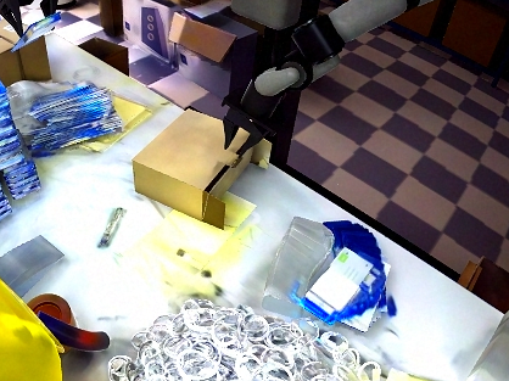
In this picture, how far from the camera is the white card at (353, 270) (centimeters)? A rough figure will do.
approximately 80 cm
Please check if the white card at (353, 270)'s width goes beyond 3 cm. Return a boolean.
true
